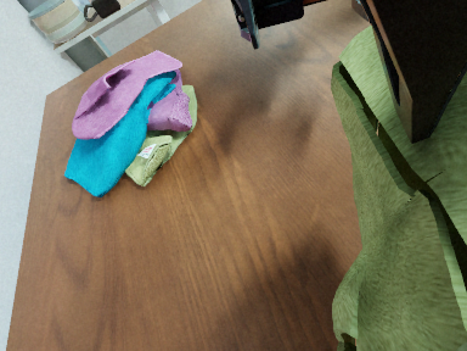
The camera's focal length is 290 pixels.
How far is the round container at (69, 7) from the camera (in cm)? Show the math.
Actual size ≈ 15.7 cm
Edges: (39, 28), (76, 6)
Size in pixels = sqrt((76 - 39)^2 + (28 - 6)^2) = 43 px
Distance from the camera = focal length * actual size / size in pixels = 290 * 15.7 / 43 = 105.9 cm
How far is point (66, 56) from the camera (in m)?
1.21
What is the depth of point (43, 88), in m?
0.84
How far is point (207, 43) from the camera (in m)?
0.66
